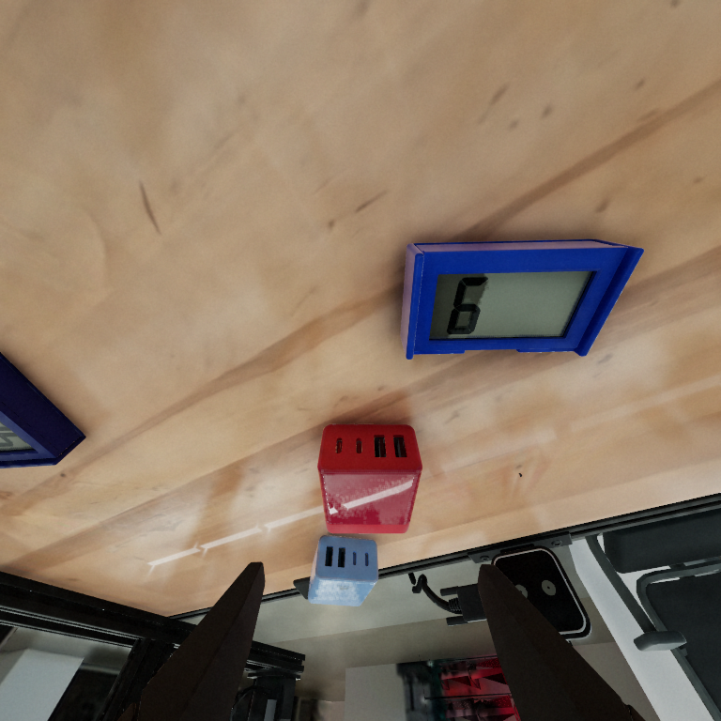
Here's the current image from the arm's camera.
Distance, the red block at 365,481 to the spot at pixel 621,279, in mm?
110
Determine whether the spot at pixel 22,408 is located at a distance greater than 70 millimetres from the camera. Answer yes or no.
yes
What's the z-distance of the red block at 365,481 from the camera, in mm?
109
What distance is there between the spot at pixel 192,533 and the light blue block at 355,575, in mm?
127
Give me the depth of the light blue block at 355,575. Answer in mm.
179
